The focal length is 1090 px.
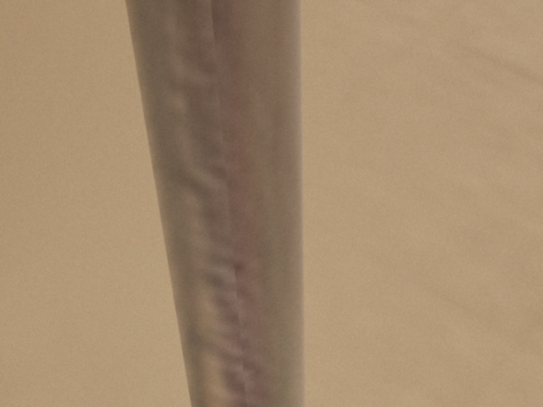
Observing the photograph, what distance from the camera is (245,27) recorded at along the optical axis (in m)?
0.138

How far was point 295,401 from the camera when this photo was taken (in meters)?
0.209

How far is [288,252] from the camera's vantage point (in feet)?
0.575

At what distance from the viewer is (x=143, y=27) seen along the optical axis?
142mm

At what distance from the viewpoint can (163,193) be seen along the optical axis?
16.6 centimetres

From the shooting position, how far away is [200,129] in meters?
0.150

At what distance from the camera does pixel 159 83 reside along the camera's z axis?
0.148 m

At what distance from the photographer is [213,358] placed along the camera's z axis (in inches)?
7.53

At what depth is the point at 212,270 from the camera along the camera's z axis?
0.566 ft
